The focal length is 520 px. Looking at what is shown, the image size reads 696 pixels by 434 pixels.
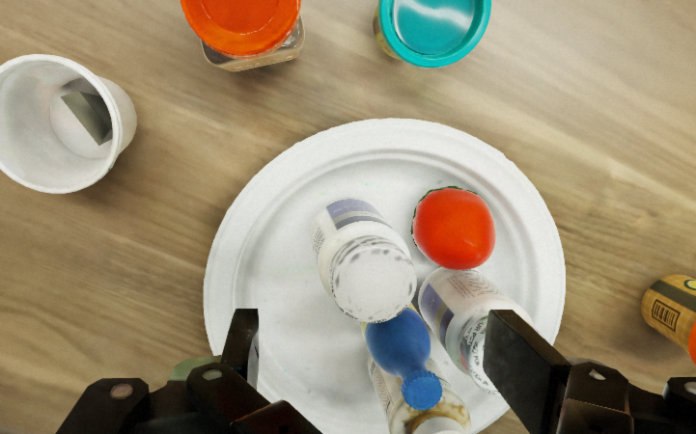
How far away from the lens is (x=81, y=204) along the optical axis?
0.294m

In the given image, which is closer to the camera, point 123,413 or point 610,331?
point 123,413

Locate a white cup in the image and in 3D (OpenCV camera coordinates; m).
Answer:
(10, 123), at (-0.163, -0.045, 0.236)

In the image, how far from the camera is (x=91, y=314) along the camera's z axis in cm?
31.0

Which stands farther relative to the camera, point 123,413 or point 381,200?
point 381,200

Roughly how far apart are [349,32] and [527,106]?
0.112m

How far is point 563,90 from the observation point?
12.44 inches

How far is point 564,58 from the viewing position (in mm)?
312

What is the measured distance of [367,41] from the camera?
11.61 inches

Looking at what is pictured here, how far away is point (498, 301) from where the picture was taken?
271 millimetres

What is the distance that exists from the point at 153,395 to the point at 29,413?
11.25 inches

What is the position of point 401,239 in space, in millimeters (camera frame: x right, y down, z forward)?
(25, 11, 254)

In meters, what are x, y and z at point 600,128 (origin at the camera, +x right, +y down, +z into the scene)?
(0.147, -0.051, 0.324)

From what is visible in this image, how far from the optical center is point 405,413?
26.3 centimetres

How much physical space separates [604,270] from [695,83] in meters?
0.119

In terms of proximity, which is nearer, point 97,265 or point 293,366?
point 97,265

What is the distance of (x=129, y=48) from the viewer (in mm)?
279

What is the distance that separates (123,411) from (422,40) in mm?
211
